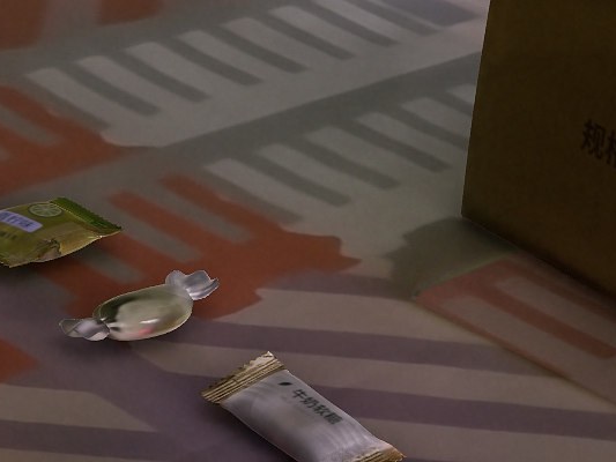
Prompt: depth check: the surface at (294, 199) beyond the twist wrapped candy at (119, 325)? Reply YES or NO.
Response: YES

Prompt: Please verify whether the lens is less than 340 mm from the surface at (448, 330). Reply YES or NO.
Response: NO

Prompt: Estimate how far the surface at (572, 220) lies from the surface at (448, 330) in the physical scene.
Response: 60 mm

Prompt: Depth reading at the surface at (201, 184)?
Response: 813 mm

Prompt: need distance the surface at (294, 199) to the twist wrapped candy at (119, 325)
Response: 126 mm

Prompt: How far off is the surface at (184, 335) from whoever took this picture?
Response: 717 mm

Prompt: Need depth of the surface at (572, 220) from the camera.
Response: 767 mm

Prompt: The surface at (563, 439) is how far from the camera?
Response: 685 mm

